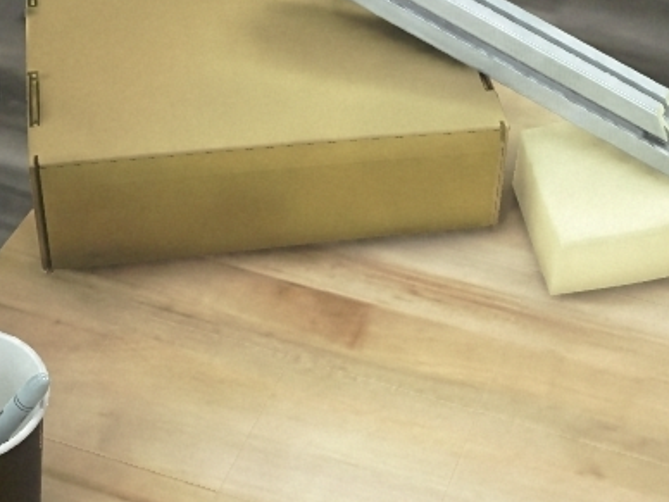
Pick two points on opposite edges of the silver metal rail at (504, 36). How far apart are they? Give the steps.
Physical size ≈ 5.0 cm
Edges: (484, 74), (520, 8)
Apparent size = √((520 − 484)² + (74 − 8)²) = 75 px
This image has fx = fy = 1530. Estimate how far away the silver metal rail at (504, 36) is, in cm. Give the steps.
Distance from the camera = focal length × physical size ÷ apparent size = 1530 × 5.0 ÷ 75 = 102.0 cm
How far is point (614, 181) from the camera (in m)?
1.001
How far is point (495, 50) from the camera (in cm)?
101.9
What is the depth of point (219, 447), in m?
0.890
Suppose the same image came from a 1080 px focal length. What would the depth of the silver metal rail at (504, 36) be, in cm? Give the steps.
Distance from the camera = focal length × physical size ÷ apparent size = 1080 × 5.0 ÷ 75 = 72.0 cm
